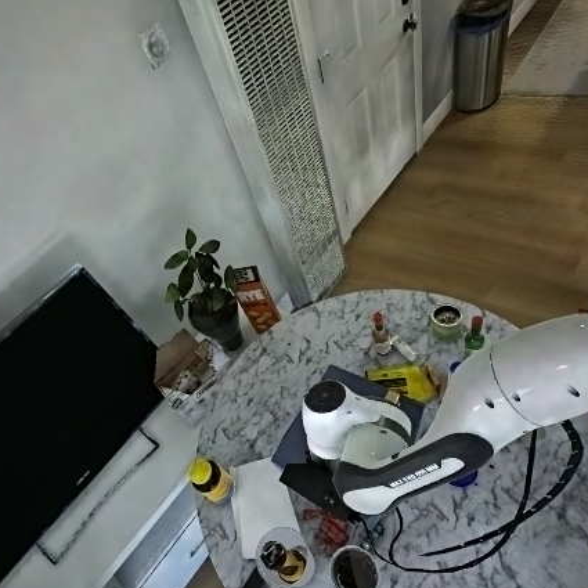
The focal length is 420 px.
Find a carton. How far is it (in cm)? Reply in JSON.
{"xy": [202, 368], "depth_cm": 158.2}
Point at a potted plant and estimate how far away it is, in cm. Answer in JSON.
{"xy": [222, 318], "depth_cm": 142.8}
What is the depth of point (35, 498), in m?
1.281
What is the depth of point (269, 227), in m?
2.039
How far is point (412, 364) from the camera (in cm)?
122.2
